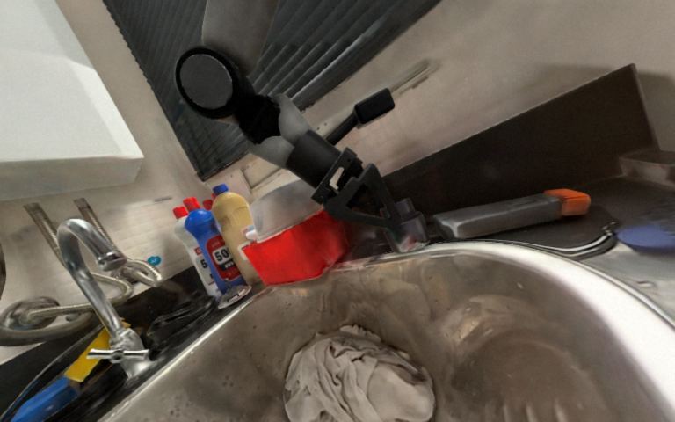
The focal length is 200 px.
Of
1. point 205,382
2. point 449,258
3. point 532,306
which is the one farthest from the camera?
point 205,382

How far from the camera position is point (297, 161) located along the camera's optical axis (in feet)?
0.717

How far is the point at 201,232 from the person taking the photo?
1.472ft

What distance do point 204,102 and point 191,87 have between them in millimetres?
16

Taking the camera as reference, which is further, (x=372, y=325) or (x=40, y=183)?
(x=40, y=183)

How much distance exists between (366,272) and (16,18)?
72.1cm

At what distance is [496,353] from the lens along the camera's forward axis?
0.586 ft

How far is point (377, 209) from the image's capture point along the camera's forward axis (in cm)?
30.1

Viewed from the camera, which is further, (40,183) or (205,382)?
(40,183)

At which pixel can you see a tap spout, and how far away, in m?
[68, 234], 0.236 m

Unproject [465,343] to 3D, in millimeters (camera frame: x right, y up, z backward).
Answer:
(141, -146, -216)

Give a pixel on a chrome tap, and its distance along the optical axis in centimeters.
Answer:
(137, 372), 27.3 centimeters

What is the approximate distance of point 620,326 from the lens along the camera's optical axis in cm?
9.2

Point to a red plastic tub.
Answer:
(296, 258)

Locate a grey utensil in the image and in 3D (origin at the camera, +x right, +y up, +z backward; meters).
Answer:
(557,209), at (0.200, 0.001, -0.178)

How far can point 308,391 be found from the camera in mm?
286

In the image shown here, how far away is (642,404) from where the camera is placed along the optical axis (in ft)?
0.265

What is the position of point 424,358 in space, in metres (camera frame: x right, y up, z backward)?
(0.121, -0.205, -0.274)

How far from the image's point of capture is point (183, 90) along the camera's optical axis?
193 millimetres

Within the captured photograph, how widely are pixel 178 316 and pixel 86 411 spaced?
5.31 inches

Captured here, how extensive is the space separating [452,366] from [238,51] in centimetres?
41.1
